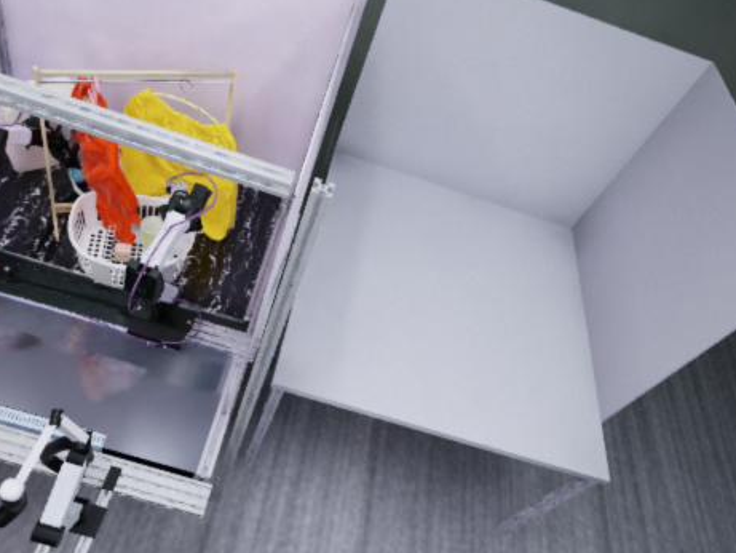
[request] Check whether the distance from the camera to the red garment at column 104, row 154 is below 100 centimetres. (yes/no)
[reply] No.
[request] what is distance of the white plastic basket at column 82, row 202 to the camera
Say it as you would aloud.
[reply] One hundred ninety-six centimetres.
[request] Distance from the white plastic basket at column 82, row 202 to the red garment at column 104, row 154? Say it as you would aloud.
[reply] Twenty-seven centimetres.
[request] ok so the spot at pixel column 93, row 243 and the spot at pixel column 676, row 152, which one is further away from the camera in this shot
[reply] The spot at pixel column 676, row 152.
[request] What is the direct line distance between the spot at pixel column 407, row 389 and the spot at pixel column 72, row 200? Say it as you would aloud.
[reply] One hundred forty-two centimetres.
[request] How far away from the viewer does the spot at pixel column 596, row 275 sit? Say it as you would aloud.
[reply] Two hundred sixty-five centimetres.
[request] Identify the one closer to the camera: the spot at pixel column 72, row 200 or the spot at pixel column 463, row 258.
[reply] The spot at pixel column 72, row 200.
